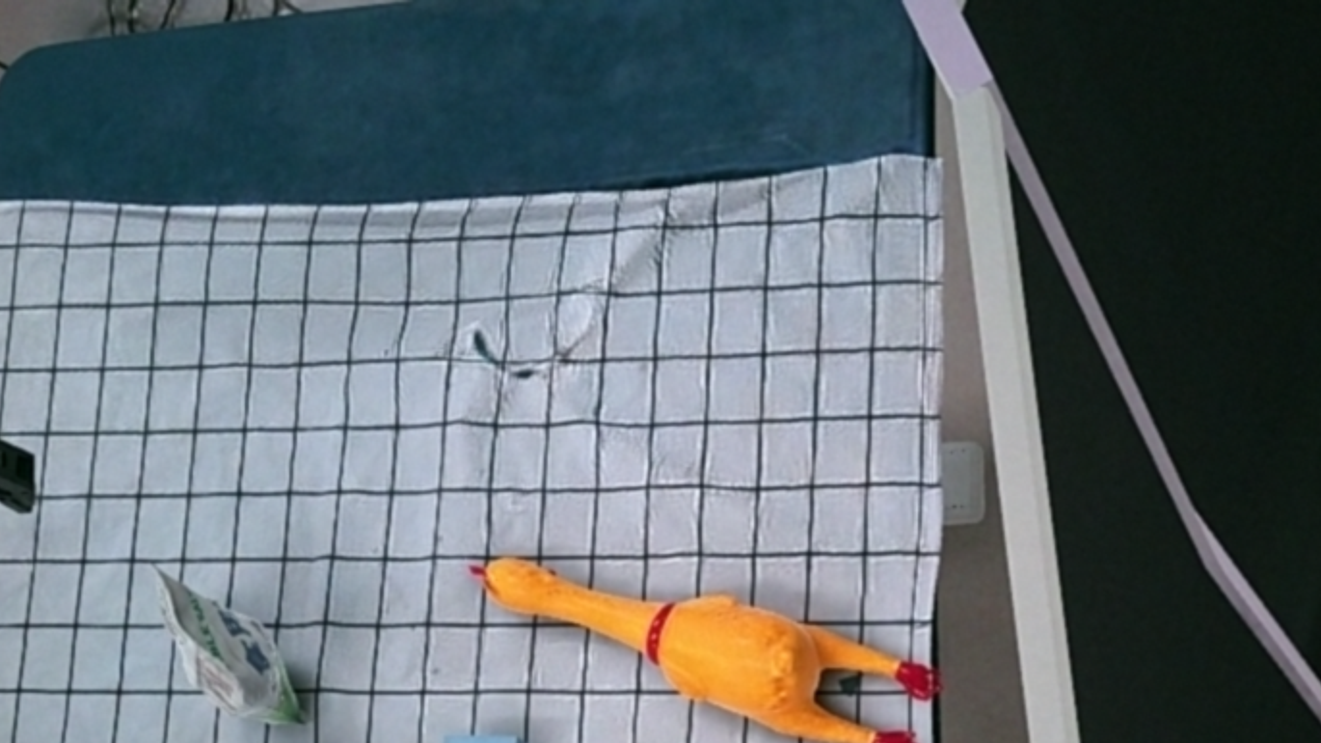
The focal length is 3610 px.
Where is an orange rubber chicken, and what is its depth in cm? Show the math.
Position in the image: (697, 632)
Edges: (683, 694), (718, 594)
Apparent size = √((718 − 683)² + (694 − 594)²) = 106 px
Actual size ≈ 7.1 cm
Depth = focal length × actual size ÷ apparent size = 3610 × 7.1 ÷ 106 = 241.8 cm
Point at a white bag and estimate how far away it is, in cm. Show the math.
Position in the image: (247, 660)
Edges: (183, 666), (262, 625)
Apparent size = √((262 − 183)² + (666 − 625)²) = 89 px
Actual size ≈ 6.3 cm
Depth = focal length × actual size ÷ apparent size = 3610 × 6.3 ÷ 89 = 255.5 cm
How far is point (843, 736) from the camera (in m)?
2.397
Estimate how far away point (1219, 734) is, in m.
1.922
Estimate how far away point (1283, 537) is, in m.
2.334
